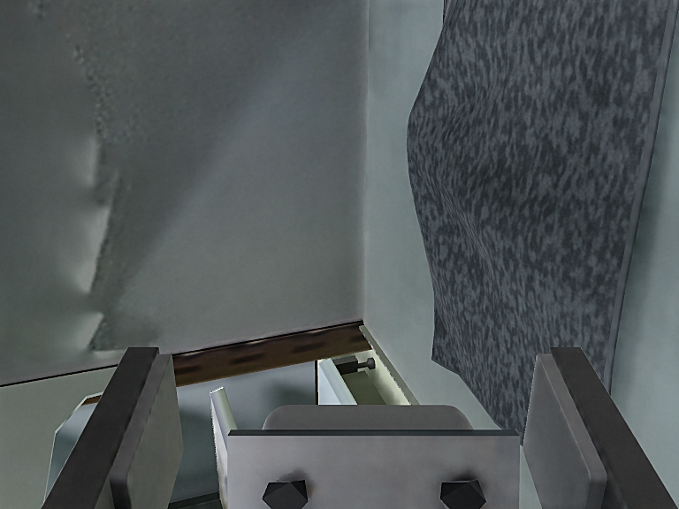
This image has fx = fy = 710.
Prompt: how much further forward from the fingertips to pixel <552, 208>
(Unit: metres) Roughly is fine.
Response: 0.13 m in the pointing direction.

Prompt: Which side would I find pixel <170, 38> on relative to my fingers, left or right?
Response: Left, judging by the image.

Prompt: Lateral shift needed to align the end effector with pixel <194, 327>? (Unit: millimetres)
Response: Estimate: 113 mm to the left.

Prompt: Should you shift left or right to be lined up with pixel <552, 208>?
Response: Right, as far as I can tell.

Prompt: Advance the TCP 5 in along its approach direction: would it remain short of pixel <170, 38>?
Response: Yep

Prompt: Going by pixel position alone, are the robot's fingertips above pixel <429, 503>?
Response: Yep.

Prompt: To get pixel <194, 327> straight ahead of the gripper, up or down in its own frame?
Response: Move the gripper down.

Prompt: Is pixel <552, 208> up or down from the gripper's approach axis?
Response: You'd move down.

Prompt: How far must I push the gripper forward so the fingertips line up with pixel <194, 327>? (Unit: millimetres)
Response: Pixel <194, 327>: 332 mm.

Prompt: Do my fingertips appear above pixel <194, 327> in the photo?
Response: Nope.

